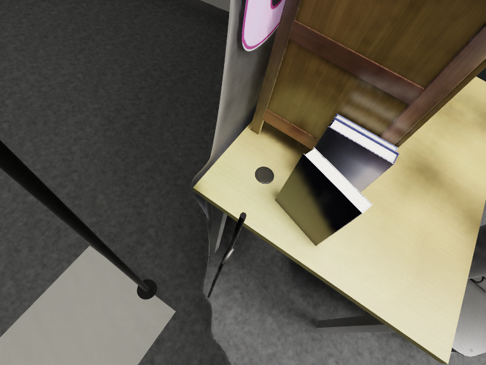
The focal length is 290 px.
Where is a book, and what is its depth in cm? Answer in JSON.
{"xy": [310, 199], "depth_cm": 70.0}
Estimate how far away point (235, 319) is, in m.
1.36
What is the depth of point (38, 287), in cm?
130.2
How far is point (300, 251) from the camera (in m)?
0.78
